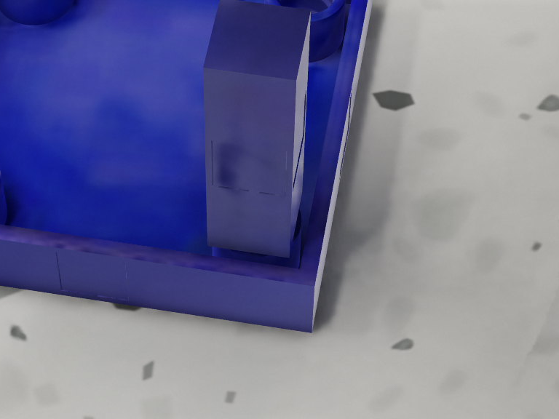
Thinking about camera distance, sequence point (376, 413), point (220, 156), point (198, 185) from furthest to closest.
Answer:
point (198, 185), point (376, 413), point (220, 156)

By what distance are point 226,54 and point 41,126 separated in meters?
0.161

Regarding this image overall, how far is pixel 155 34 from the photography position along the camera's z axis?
2.478 feet

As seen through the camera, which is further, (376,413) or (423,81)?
(423,81)

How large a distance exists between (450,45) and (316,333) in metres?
0.151

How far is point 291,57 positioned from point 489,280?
0.153 m

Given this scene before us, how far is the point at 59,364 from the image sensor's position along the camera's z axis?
67.2cm

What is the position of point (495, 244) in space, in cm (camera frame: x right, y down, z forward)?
(8.2, 1.3, 70.6)

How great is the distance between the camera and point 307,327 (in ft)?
2.227

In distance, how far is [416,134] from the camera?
73.6 centimetres

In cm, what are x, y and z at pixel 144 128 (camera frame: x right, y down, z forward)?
(-5.3, -3.2, 72.7)

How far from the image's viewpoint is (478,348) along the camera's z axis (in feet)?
2.229

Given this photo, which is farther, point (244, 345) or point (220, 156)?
point (244, 345)

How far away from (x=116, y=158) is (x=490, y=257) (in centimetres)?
14.9

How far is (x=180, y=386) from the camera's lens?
0.668 m

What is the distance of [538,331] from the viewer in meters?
0.684

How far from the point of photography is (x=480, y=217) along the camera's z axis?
713mm
